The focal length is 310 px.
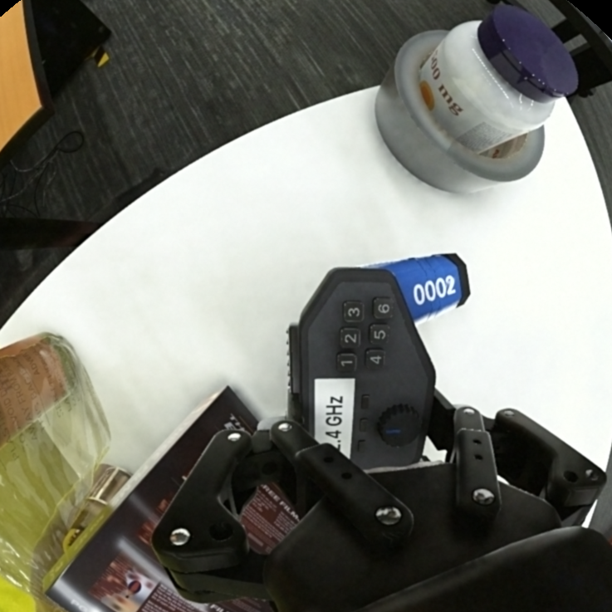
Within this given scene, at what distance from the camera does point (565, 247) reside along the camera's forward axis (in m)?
0.19

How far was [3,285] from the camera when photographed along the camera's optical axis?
2.862ft

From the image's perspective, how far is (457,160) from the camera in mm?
136

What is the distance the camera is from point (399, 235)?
189mm

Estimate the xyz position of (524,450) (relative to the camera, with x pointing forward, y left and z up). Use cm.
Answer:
(9.5, -9.3, -5.6)

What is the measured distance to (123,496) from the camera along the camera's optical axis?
0.380 ft

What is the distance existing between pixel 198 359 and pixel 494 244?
0.23m

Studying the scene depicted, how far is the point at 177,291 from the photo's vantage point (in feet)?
0.62

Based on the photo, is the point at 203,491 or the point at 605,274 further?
the point at 605,274

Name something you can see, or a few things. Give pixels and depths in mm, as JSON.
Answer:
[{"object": "gray duct tape roll", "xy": [412, 139], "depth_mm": 147}]

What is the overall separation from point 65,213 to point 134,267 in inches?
41.77

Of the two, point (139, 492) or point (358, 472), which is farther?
point (139, 492)

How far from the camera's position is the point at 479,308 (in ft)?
0.65

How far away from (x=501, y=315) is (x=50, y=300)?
13.84 inches

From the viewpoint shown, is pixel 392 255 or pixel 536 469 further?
pixel 392 255

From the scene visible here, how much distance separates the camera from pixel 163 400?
20.2 cm

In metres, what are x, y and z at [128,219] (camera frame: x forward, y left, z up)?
(0.180, 0.119, 0.063)

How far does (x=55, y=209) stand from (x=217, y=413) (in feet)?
3.91
